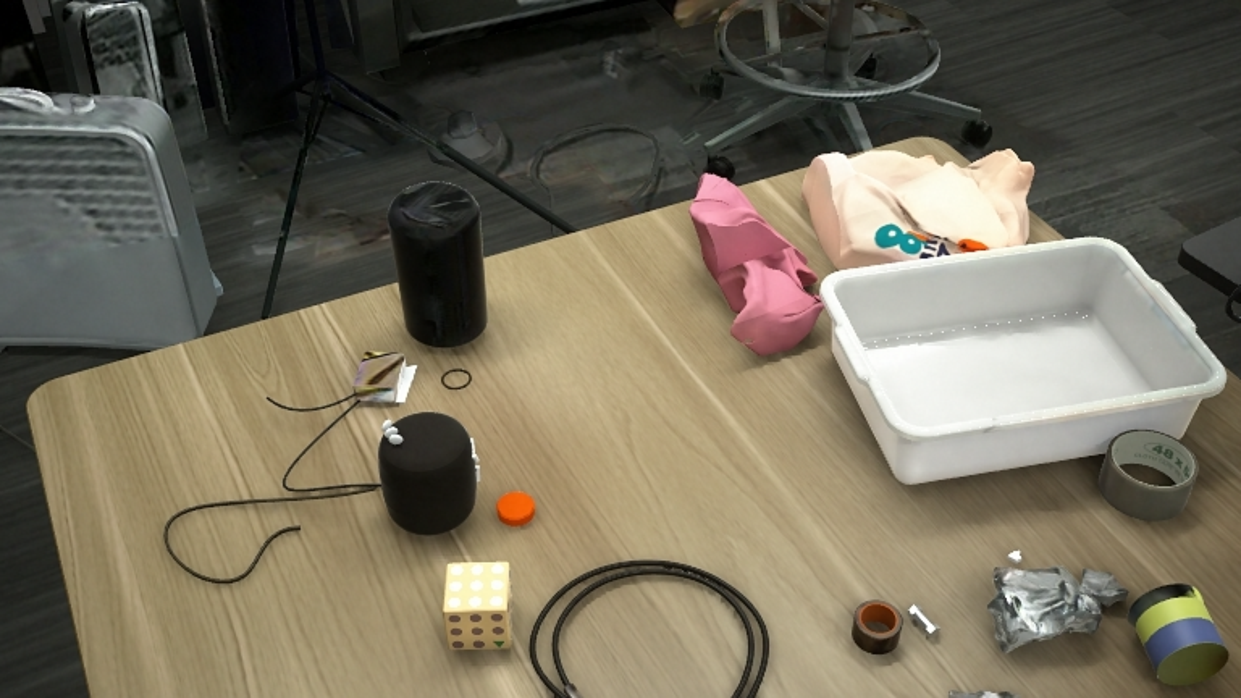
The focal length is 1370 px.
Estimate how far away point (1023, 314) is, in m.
1.585
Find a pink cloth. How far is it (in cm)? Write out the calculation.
Pixel: (744, 262)
Edge pixels: (711, 274), (791, 244)
Apparent size = √((791 − 711)² + (274 − 244)²) = 85 px
Real size ≈ 10.2 cm
Depth = focal length × real size / apparent size = 1370 × 10.2 / 85 = 164.4 cm
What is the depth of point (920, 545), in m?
1.334
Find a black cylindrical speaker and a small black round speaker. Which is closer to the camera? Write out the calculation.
Black cylindrical speaker: at (454, 283), depth ≈ 149.6 cm
Small black round speaker: at (419, 459), depth ≈ 128.5 cm
Depths: 128.5 < 149.6
Closer to the camera: small black round speaker
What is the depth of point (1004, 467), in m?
1.397
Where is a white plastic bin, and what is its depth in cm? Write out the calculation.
Pixel: (967, 336)
Edge pixels: (846, 382), (1195, 326)
Apparent size = √((1195 − 846)² + (382 − 326)²) = 353 px
Real size ≈ 37.9 cm
Depth = focal length × real size / apparent size = 1370 × 37.9 / 353 = 147.1 cm
